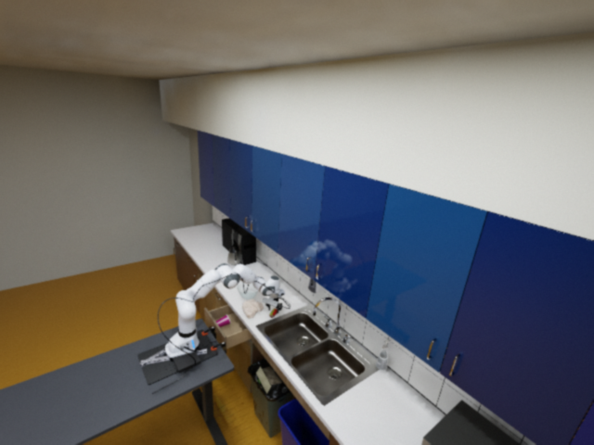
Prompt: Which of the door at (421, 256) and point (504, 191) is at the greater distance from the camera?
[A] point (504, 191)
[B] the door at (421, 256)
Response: [B]

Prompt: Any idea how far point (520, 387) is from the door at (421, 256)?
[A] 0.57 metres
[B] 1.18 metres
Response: [A]

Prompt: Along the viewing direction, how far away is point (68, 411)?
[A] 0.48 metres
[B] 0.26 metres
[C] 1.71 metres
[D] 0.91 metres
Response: [C]

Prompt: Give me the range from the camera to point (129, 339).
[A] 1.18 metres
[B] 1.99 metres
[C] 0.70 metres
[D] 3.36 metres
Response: [D]

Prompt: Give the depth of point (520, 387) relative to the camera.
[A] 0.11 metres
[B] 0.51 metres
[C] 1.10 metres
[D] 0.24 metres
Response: [C]

